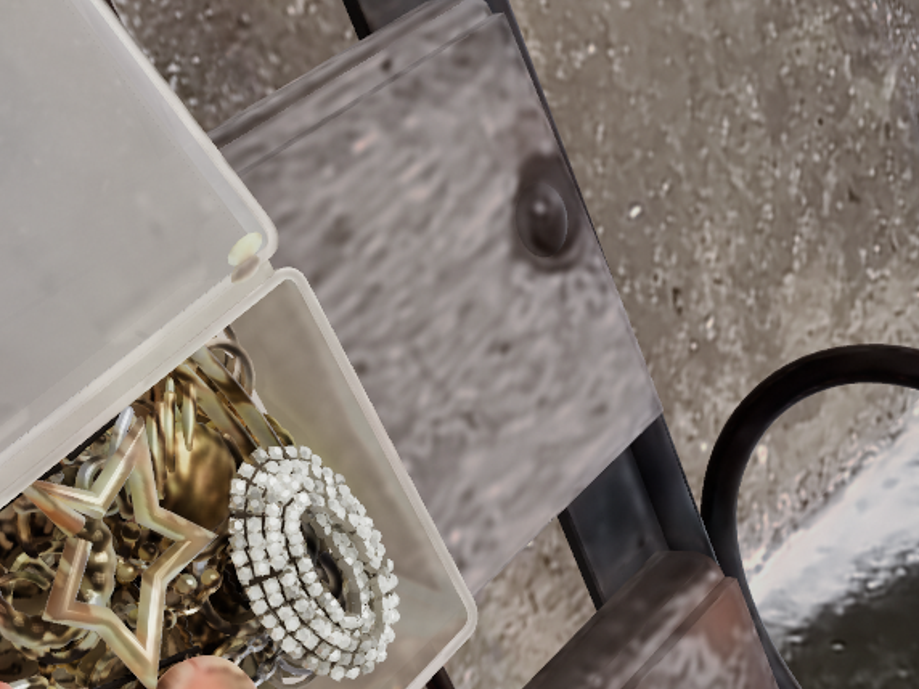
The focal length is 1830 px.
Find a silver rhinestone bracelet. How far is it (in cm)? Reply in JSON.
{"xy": [256, 509], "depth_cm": 28.6}
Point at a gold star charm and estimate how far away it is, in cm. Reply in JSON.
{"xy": [63, 601], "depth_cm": 26.7}
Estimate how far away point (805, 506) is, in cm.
121.5
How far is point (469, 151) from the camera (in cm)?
34.6
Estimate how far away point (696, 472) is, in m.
1.14
